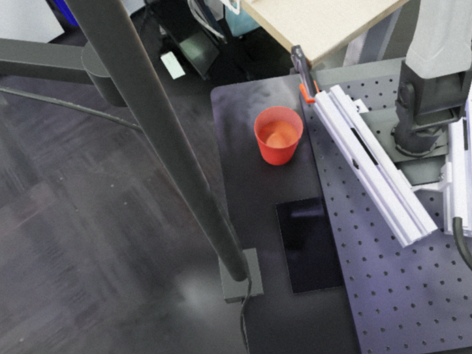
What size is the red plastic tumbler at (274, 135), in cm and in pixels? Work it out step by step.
True size ≈ 9.3 cm
Endpoints: (264, 159), (287, 107)
Apparent size = √((287 - 264)² + (159 - 107)²) = 57 px
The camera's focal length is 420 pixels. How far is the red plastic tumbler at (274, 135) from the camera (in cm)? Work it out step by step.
Distance = focal length × true size / apparent size = 420 × 9.3 / 57 = 68.5 cm
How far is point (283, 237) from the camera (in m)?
0.655
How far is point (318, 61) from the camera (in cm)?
77.0
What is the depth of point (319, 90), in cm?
74.5
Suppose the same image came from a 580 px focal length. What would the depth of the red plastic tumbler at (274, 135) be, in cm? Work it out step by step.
Distance = focal length × true size / apparent size = 580 × 9.3 / 57 = 94.6 cm
